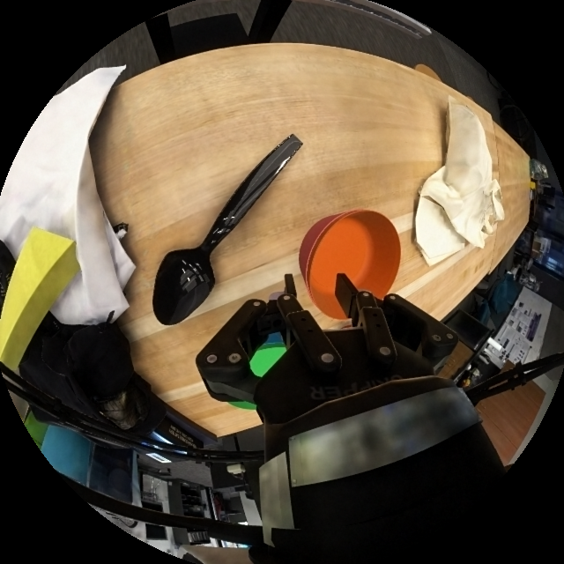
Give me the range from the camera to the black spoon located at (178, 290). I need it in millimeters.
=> 188 mm
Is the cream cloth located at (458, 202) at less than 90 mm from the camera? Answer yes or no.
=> no
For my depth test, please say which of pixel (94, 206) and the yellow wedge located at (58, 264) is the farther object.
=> pixel (94, 206)
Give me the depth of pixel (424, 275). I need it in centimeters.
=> 32.8 cm
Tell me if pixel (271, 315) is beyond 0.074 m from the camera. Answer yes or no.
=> yes
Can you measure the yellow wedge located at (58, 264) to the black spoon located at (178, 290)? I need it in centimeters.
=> 12.7 cm
